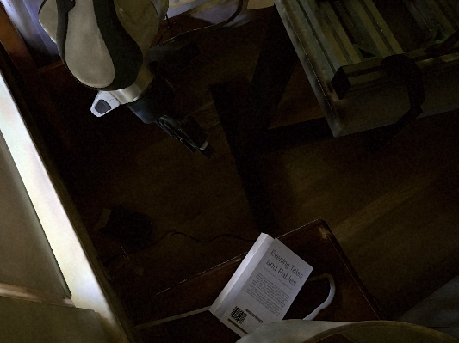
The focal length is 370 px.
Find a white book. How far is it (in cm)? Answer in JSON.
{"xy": [245, 290], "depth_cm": 71.6}
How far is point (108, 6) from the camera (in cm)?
37.0
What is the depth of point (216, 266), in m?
0.79
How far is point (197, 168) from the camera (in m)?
1.43
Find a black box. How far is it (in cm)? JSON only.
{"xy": [133, 228], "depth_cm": 130.8}
